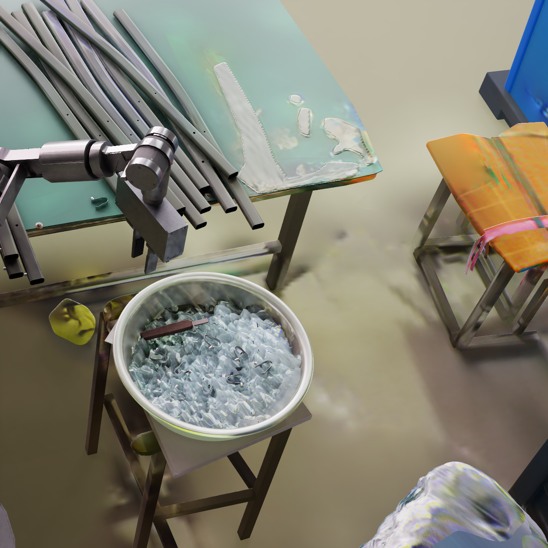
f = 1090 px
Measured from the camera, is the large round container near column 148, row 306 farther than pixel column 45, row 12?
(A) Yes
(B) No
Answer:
B
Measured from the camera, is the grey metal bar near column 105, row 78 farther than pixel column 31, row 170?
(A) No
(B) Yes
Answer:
B
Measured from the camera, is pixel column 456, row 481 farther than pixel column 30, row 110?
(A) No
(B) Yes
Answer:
A
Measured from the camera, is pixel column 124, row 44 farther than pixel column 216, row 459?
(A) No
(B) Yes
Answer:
B
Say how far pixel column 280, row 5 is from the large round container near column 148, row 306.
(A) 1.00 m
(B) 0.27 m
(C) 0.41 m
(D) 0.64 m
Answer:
A
